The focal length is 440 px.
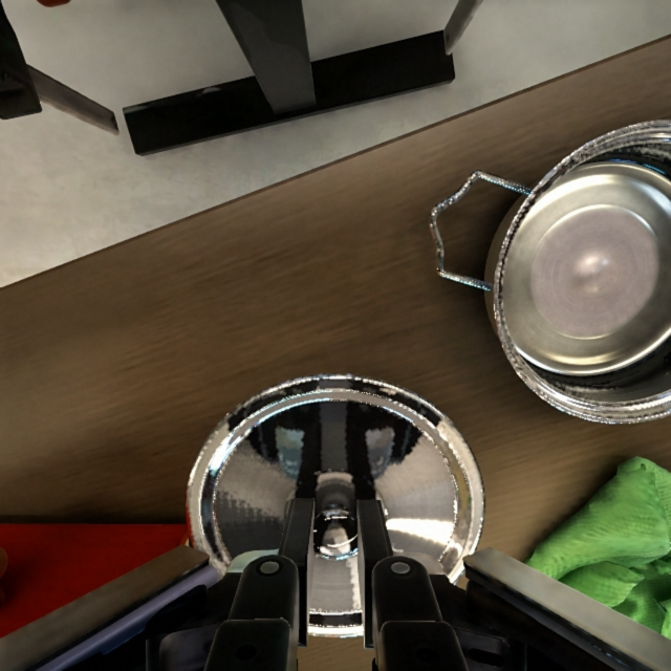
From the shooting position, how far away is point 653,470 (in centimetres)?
18.1

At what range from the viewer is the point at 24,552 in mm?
174

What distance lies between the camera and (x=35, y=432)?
191 millimetres

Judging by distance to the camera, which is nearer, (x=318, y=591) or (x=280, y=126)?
(x=318, y=591)

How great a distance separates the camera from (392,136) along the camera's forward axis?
821 millimetres

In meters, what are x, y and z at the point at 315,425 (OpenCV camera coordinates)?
(-0.006, 0.028, 0.139)

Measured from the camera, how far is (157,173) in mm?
835

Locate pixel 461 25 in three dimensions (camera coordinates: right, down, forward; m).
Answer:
(0.084, -0.206, 0.294)

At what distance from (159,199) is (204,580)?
87.4cm

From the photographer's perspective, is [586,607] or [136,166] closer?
[586,607]

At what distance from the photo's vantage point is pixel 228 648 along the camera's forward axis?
0.07 m

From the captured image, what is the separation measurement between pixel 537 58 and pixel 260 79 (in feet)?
1.72

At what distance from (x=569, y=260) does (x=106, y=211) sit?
34.93 inches

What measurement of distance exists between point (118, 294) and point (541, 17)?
925 mm

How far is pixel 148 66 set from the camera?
793 mm

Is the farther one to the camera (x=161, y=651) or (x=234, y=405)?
(x=234, y=405)

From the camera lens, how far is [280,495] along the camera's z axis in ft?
0.47
